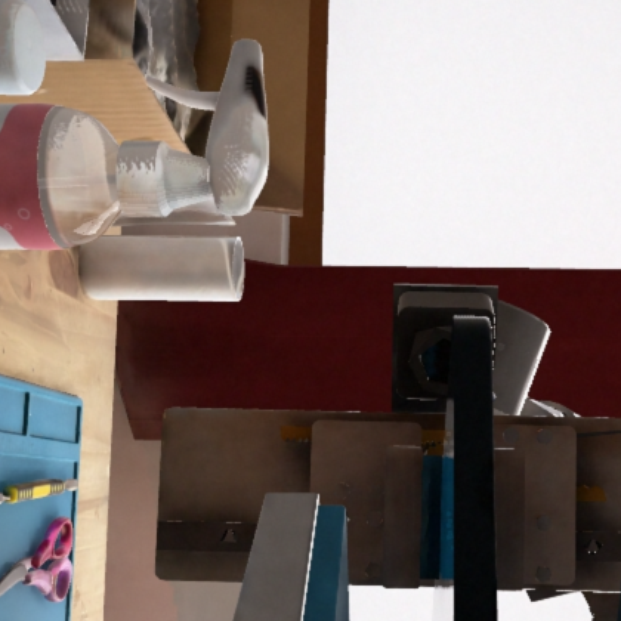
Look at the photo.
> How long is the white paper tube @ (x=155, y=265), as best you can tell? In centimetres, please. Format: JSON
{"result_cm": 11.7}
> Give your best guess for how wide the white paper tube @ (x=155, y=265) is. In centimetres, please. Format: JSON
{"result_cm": 4.6}
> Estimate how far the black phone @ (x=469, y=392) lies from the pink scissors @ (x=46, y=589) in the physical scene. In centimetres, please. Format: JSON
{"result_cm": 58.1}
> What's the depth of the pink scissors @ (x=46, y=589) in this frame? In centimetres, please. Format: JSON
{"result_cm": 63.7}
